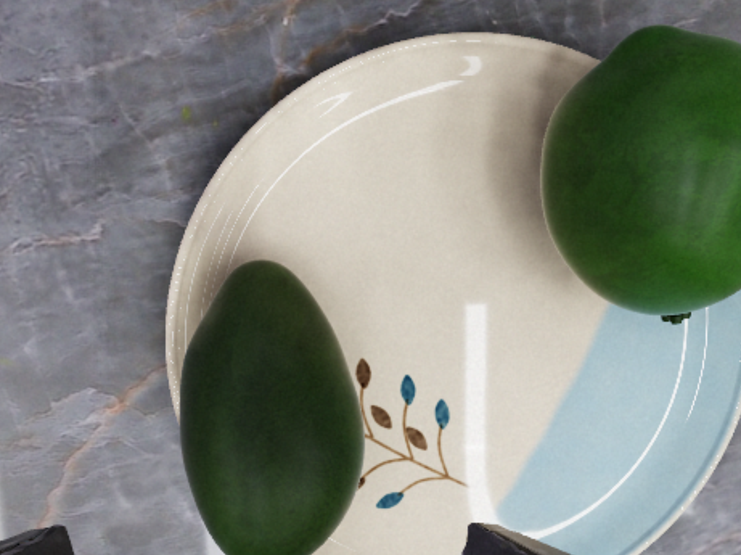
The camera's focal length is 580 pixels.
Which one's nearer to the gripper jaws — the large green fruit or the dark green avocado at pixel (275, 512)?
Answer: dark green avocado
Along the approach axis, how far is the point at (630, 448) ahead of the jaws? Measure in inches.
Answer: 3.7
Need the left-right offset of the point at (630, 448) wrt the fingertips. Measure in inches. Use signs: + is right.
Answer: 5.3
